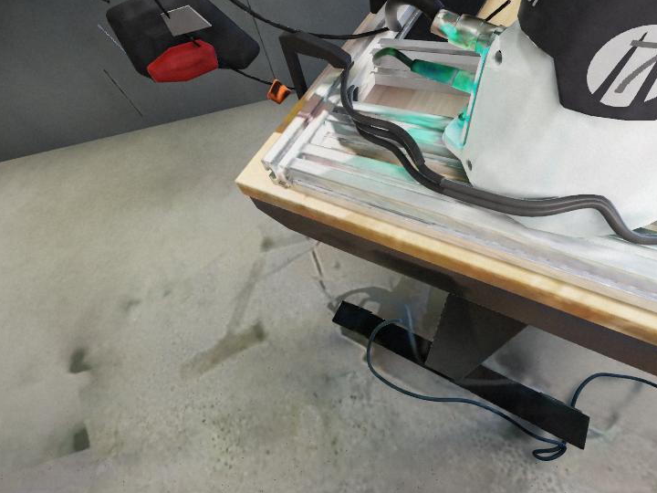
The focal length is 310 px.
Looking through the camera, pixel (494, 105) is about 0.202 metres away.
The distance between the lens and pixel (171, 403) is 1.016 metres.
Weighing pixel (210, 338) against pixel (408, 104) for camera distance, the nearer is pixel (408, 104).
Weighing pixel (553, 407) against pixel (228, 385) for camera distance, the nearer is pixel (553, 407).
The depth of pixel (39, 444) is 1.039 metres.
